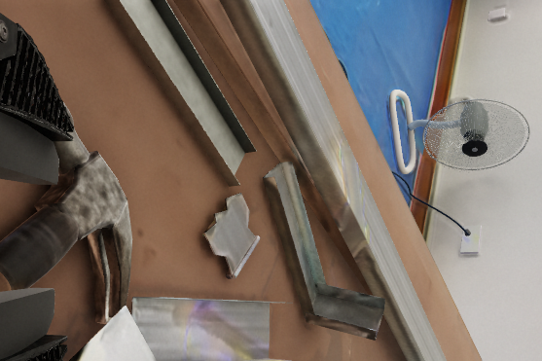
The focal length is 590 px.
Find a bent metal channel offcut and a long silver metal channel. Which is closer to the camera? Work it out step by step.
Bent metal channel offcut: pixel (360, 316), depth ≈ 49.5 cm
Long silver metal channel: pixel (307, 110), depth ≈ 44.7 cm
Depths: 44.7 < 49.5
Answer: long silver metal channel
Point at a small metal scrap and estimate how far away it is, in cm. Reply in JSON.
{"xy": [234, 235], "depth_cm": 41.2}
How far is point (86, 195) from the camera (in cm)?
28.5
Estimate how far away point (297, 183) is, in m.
0.485
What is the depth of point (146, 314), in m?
0.344
